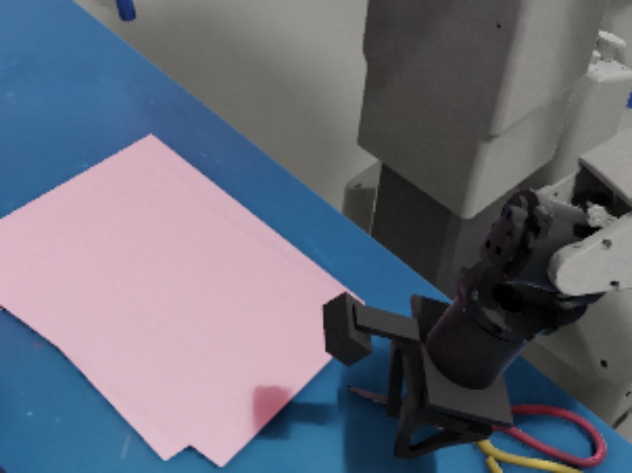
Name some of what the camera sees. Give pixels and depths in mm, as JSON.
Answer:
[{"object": "pink paper sheet", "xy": [159, 303], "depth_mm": 1046}]

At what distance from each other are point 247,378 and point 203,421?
2.23 inches

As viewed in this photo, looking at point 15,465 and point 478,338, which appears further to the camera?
point 15,465

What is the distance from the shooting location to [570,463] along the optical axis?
0.966m

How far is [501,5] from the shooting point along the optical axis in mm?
1104

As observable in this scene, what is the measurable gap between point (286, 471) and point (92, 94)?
48.9 centimetres

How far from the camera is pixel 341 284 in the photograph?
1080 mm

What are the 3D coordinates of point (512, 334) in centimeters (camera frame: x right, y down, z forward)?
(12.9, 6.5, 80.6)

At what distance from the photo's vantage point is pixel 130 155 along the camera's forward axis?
1175mm

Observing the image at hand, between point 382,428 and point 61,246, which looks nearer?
point 382,428

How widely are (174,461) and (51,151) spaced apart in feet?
1.249

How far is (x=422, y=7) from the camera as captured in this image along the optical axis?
3.864 feet

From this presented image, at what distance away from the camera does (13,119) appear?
1204 millimetres

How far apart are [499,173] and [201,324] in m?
0.407

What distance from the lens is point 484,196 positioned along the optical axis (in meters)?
1.289

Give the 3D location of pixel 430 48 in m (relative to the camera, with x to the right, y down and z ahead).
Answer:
(0.112, -0.184, 1.198)

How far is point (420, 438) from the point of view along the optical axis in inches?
38.50

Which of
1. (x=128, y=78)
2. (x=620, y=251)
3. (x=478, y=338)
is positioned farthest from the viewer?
(x=128, y=78)
